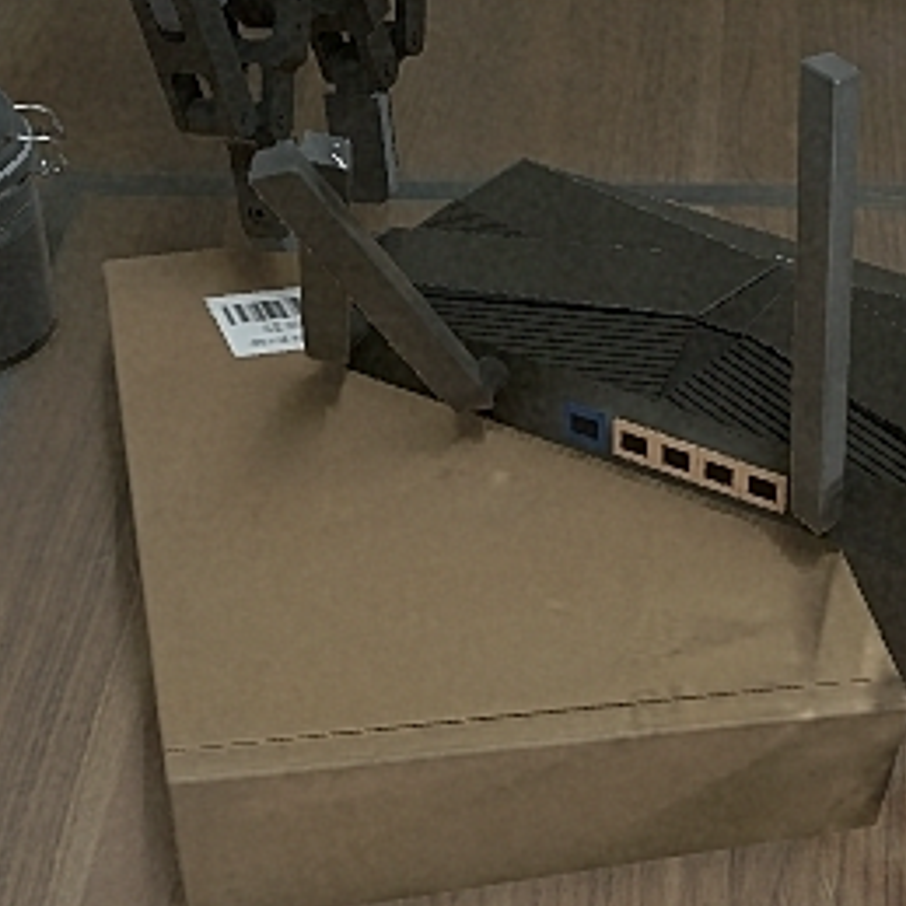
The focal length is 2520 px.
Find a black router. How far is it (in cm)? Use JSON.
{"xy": [711, 397], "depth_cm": 76.8}
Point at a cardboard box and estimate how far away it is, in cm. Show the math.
Location: (383, 690)
Endpoints: (143, 597), (737, 507)
Apparent span = √((737 - 143)² + (597 - 507)²) = 601 px
Real span ≈ 18.4 cm
Distance = focal length · real span / apparent span = 2520 · 18.4 / 601 = 77.2 cm
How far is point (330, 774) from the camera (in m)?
0.697
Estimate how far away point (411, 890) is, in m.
0.735
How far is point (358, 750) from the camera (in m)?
0.699
